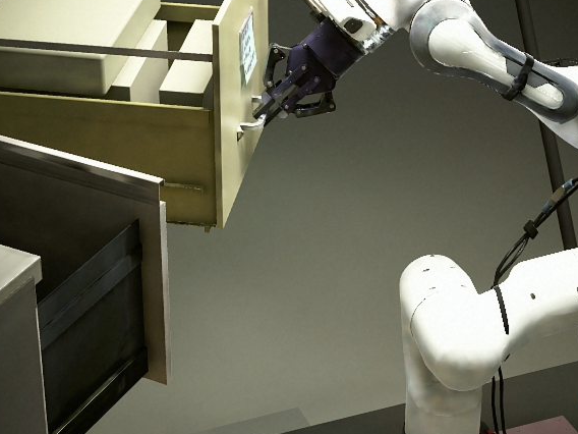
distance the spot at pixel (423, 342) to the spot at pixel (245, 15) (m): 0.5
viewer distance to the paper note seen at (247, 54) (m): 2.6
the spot at pixel (27, 82) depth estimate (m): 2.5
